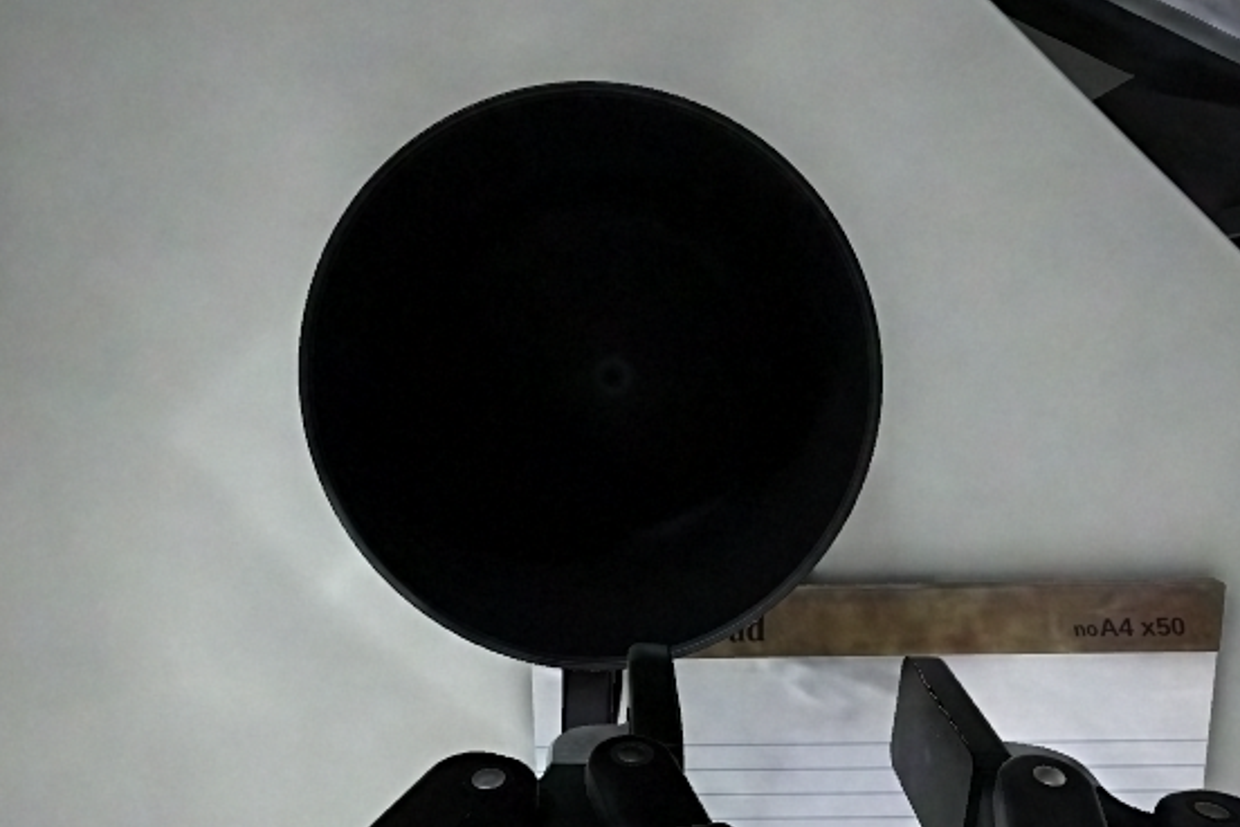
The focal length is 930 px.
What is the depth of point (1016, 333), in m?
0.281
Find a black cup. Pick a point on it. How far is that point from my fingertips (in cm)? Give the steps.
Where the fingertips would meet: pixel (780, 694), depth: about 17.2 cm
Black cup: pixel (630, 389), depth: about 28.6 cm
Ahead = object depth - fingertip depth = 28.6 - 17.2 = 11.4 cm
Right of the fingertips: about -2.9 cm
Down from the fingertips: about -7.2 cm
Distance = sqrt(ahead^2 + right^2 + down^2) = sqrt(11.4^2 + (-2.9)^2 + (-7.2)^2) = 13.8 cm
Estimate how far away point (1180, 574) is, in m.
0.294
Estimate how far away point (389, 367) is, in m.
0.254
